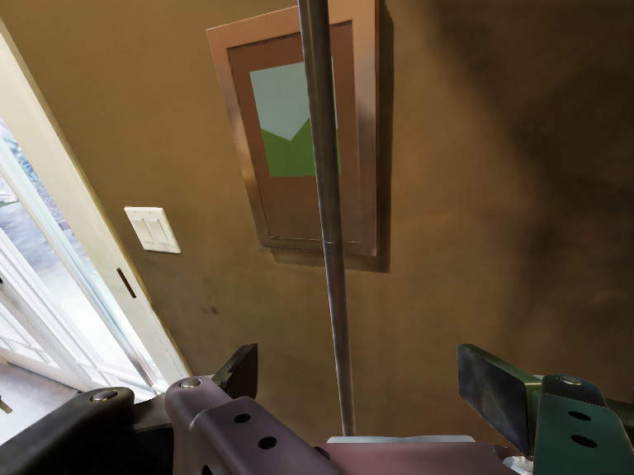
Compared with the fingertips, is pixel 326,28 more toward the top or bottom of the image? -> top
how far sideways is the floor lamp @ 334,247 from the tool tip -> left 0.2 centimeters
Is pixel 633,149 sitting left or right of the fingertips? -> right
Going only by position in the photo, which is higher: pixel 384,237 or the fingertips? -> pixel 384,237
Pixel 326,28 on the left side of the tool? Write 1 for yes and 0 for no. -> 1
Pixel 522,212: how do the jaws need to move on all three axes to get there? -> right 25.1 centimeters, then up 10.9 centimeters, then forward 21.2 centimeters
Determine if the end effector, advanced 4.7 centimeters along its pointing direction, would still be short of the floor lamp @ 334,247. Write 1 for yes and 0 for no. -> 1
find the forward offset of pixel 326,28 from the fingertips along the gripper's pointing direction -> 1.4 centimeters
